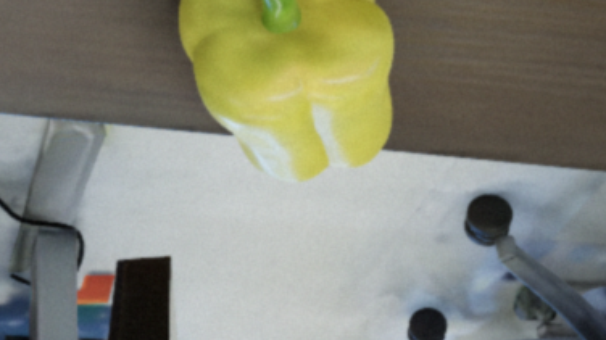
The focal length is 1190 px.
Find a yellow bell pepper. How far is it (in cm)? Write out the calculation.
Position in the image: (294, 73)
Edges: (188, 56), (392, 56)
Apparent size = 392 - 188 = 204 px
Real size ~ 4.4 cm
Distance = focal length * real size / apparent size = 1190 * 4.4 / 204 = 25.7 cm
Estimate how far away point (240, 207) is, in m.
1.786
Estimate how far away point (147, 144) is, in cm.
162.8
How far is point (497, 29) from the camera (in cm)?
30.6
